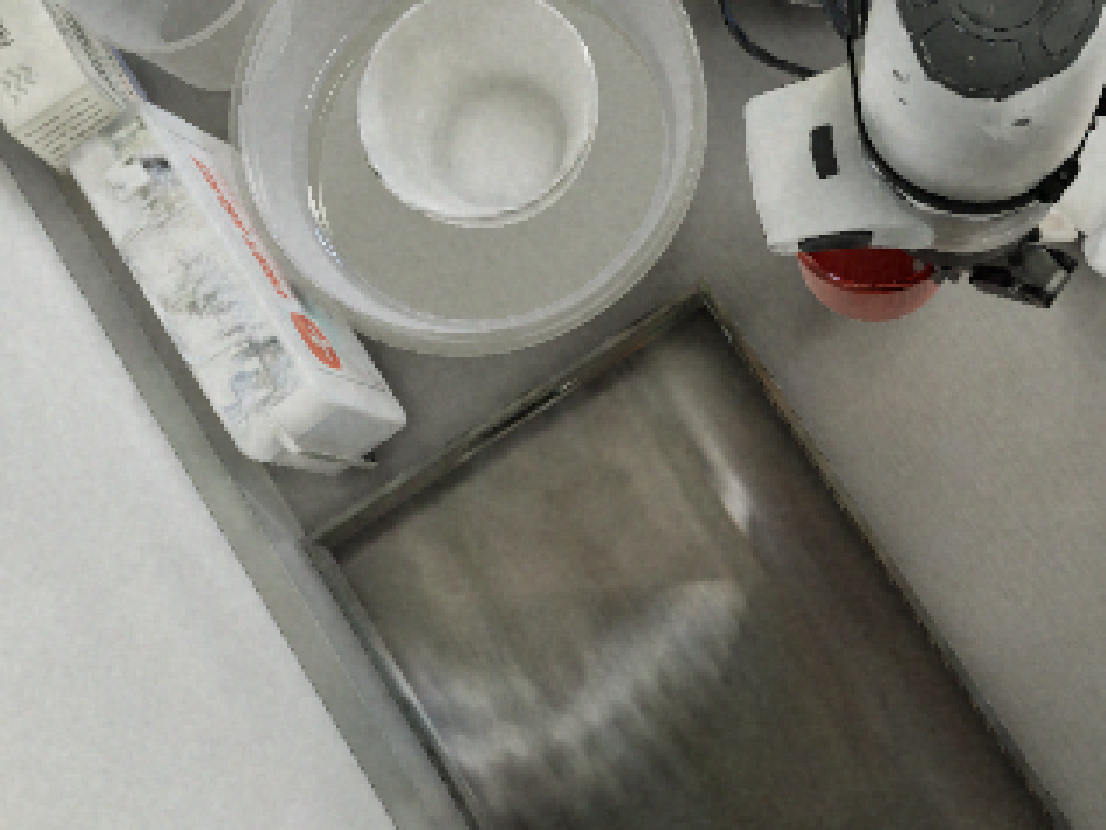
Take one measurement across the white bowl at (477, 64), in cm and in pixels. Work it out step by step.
Actual span ≈ 13.1 cm
Edges: (357, 106), (598, 106)
Span in pixels = 598 - 357 = 241 px
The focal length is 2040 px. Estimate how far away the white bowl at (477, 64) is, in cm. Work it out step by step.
Distance = focal length × actual span / span in pixels = 2040 × 13.1 / 241 = 110.9 cm
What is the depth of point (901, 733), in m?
1.08
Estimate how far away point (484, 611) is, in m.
1.12
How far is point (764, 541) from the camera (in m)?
1.11
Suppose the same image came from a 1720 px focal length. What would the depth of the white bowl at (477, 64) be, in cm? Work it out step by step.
Distance = focal length × actual span / span in pixels = 1720 × 13.1 / 241 = 93.5 cm
